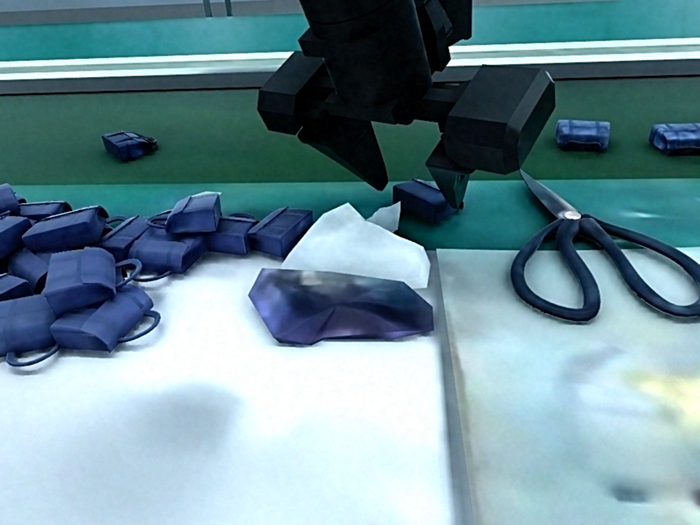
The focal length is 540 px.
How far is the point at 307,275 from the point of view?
0.320m

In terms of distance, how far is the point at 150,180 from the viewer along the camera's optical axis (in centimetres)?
48.2

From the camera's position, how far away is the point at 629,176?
440 millimetres

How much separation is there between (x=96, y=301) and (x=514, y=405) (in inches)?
8.90

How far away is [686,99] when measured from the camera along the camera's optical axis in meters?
0.593

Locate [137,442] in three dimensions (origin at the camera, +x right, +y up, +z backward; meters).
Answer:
(-0.095, -0.080, -0.240)

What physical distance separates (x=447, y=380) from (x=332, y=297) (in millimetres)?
80

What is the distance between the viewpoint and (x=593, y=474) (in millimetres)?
215

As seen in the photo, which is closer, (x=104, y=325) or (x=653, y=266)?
(x=104, y=325)

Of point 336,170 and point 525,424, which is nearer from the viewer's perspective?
point 525,424

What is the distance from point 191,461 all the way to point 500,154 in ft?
0.676

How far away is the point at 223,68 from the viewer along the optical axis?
0.807 meters

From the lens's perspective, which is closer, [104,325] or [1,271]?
[104,325]

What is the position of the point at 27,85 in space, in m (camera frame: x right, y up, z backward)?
(-0.471, 0.258, -0.784)

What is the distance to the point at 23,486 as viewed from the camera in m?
0.224

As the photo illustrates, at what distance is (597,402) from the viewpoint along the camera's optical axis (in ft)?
0.805

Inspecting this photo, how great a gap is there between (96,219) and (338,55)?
0.196m
